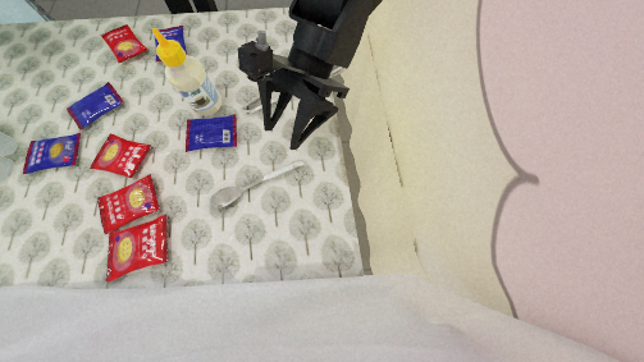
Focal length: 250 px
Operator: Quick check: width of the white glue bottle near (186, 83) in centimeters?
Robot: About 5.7 cm.
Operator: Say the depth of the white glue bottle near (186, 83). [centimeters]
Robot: About 41.2 cm.
